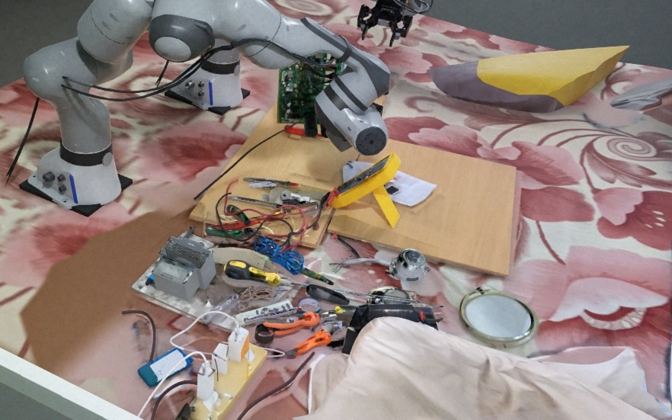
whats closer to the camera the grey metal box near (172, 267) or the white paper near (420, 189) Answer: grey metal box
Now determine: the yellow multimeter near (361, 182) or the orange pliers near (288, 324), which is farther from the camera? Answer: yellow multimeter
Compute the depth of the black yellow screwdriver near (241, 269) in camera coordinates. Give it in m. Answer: 1.54
